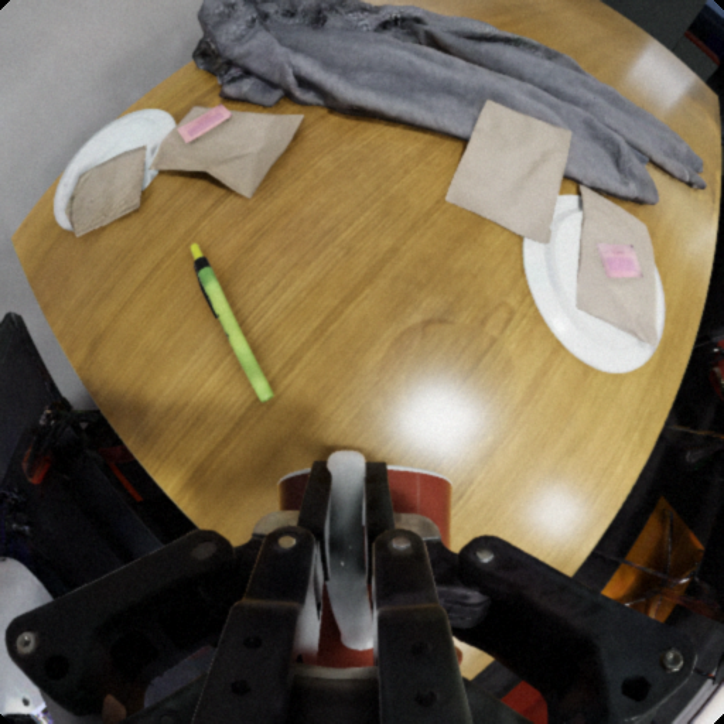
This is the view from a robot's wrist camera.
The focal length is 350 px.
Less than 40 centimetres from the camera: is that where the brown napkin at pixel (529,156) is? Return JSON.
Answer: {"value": true}
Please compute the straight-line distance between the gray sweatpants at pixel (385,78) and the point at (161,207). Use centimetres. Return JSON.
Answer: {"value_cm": 26.7}
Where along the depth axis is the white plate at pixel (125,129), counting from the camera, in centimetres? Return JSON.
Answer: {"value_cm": 28.9}
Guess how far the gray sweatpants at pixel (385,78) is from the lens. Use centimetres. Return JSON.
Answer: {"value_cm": 28.1}
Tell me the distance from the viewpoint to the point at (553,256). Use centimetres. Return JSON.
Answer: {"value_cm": 26.7}
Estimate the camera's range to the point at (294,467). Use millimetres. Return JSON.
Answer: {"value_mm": 249}
